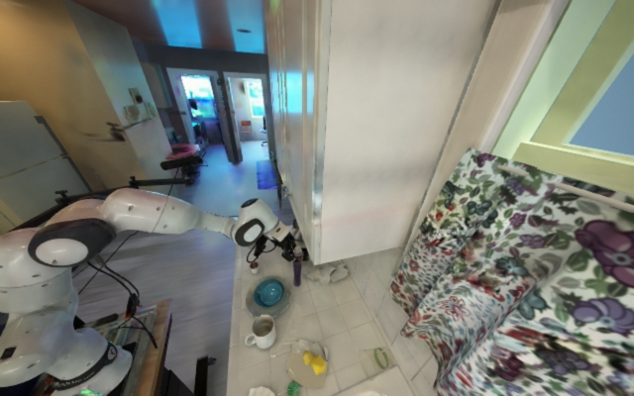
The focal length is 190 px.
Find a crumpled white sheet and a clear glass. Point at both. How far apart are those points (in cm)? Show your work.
Crumpled white sheet: pixel (337, 274), depth ≈ 103.7 cm
Clear glass: pixel (376, 364), depth ≈ 65.5 cm
Offset across the image ≈ 18.8 cm
Depth offset = 103.7 - 65.5 = 38.2 cm
Distance = √(offset across the image² + depth offset²) = √(18.8² + 38.2²) = 42.6 cm
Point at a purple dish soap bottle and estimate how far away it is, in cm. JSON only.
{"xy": [298, 266], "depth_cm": 86.9}
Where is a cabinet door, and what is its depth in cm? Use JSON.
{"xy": [300, 99], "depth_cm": 40.8}
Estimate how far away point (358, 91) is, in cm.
32.6
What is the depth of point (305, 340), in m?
0.78
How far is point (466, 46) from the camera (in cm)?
34.1
